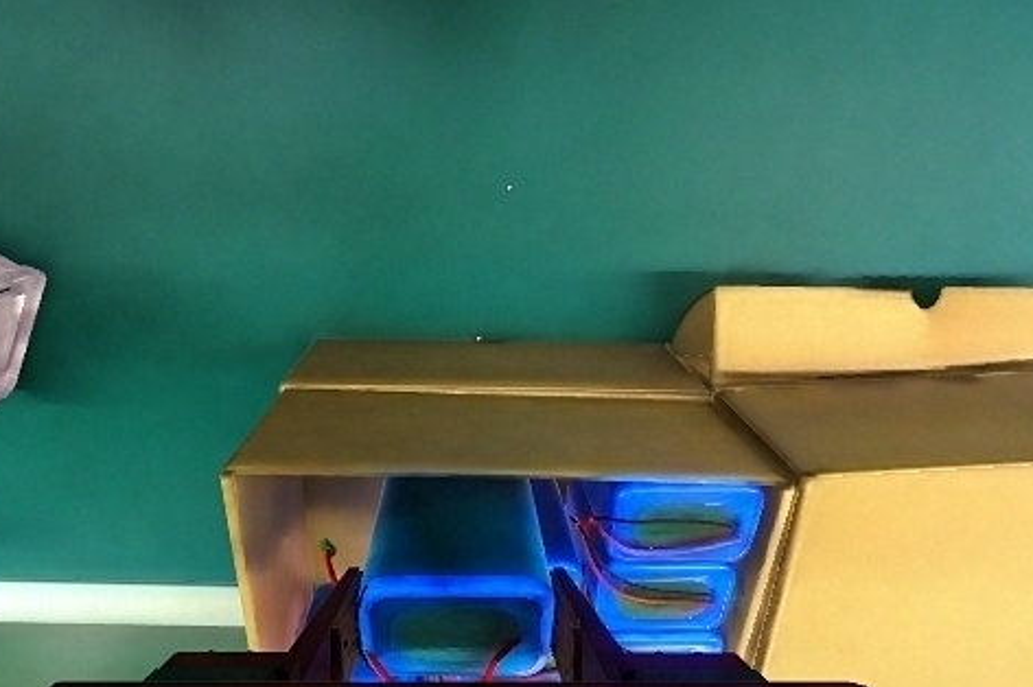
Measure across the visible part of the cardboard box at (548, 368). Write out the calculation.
Actual size: about 20.7 cm
Edges: (295, 364), (689, 371)
Size in the image = sqrt((689 - 295)^2 + (371 - 364)^2) = 394 px
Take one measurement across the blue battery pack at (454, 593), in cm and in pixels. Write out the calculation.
Actual size: about 6.5 cm
Edges: (454, 476), (454, 676)
Size in the image = 676 - 476 = 200 px
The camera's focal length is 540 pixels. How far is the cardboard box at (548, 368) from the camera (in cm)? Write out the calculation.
Depth = focal length * actual size / size in the image = 540 * 20.7 / 394 = 28.4 cm
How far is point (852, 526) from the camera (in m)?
0.198
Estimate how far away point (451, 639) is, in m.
0.159
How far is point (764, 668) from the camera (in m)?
0.229
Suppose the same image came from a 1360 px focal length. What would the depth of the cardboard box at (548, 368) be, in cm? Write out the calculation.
Depth = focal length * actual size / size in the image = 1360 * 20.7 / 394 = 71.5 cm
